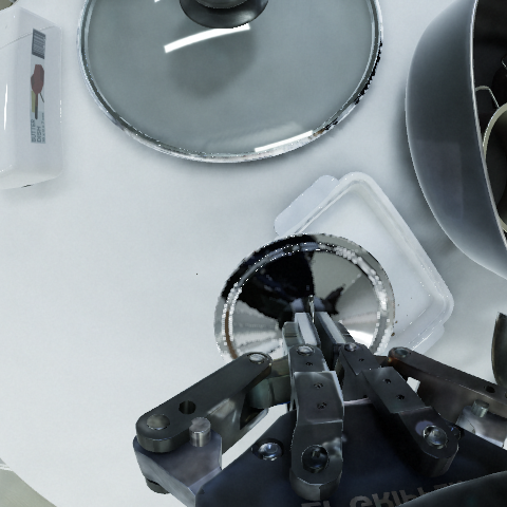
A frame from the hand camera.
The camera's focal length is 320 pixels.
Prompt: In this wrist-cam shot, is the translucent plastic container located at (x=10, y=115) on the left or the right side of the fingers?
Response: left

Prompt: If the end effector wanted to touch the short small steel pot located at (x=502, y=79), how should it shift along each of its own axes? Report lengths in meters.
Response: right 0.191 meters, then up 0.181 meters, then forward 0.072 meters

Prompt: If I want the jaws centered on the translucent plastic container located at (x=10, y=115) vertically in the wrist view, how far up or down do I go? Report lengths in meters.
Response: up 0.129 meters

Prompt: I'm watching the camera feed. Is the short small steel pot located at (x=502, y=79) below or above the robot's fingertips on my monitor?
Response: above

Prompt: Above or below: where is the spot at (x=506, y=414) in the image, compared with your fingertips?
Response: below

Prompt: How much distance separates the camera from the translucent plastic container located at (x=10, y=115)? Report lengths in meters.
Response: about 0.166 meters

